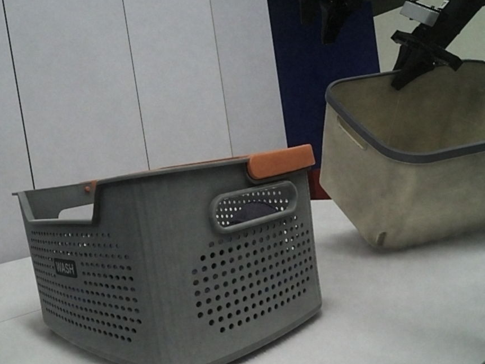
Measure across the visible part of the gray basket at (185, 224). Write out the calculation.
Physical span ≈ 34.9 cm
Edges: (38, 295), (315, 250)
Apparent span = √((315 − 38)² + (295 − 250)²) = 281 px
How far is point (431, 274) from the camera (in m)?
0.638
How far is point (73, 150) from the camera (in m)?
1.451
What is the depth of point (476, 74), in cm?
90.8
